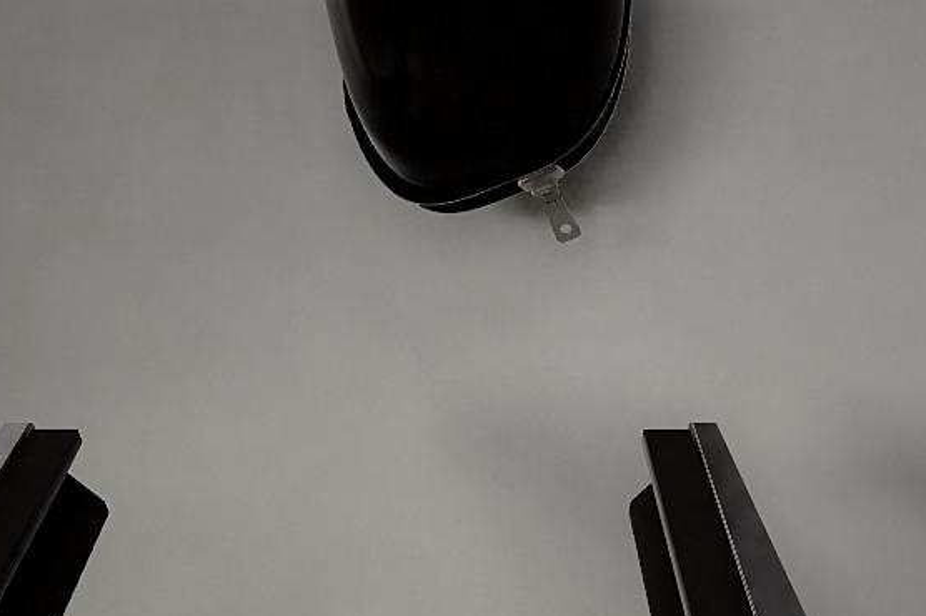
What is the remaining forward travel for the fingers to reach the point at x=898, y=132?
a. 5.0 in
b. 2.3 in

b

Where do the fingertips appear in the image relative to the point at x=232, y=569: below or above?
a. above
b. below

a

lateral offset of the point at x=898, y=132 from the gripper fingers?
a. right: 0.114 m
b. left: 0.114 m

a

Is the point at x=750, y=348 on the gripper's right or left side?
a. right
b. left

a

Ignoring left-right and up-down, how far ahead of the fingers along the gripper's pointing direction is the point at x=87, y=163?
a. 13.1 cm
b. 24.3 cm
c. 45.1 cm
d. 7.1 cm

a

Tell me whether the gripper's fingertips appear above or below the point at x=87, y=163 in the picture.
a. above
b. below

b

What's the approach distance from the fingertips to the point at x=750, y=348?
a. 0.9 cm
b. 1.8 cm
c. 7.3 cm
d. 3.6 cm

d

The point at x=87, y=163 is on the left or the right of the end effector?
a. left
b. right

a

